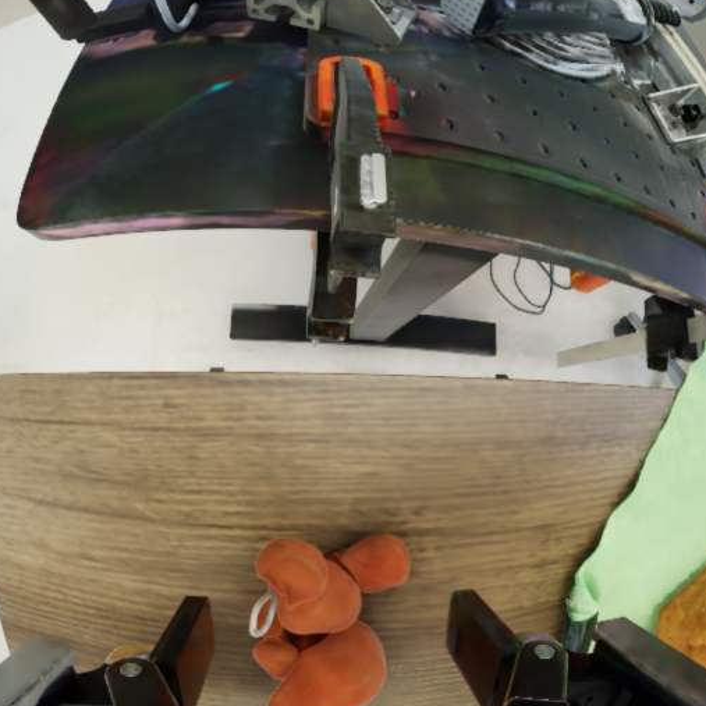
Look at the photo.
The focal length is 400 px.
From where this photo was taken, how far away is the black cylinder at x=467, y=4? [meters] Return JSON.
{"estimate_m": 0.148}
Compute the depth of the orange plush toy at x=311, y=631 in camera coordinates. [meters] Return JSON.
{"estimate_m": 0.106}
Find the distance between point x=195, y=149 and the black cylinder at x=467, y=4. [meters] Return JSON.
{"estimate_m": 0.161}
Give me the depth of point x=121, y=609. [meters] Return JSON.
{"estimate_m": 0.123}
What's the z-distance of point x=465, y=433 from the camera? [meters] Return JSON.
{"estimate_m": 0.155}
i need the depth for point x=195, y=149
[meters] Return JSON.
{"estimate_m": 0.151}
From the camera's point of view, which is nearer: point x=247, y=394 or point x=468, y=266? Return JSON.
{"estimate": "point x=247, y=394"}
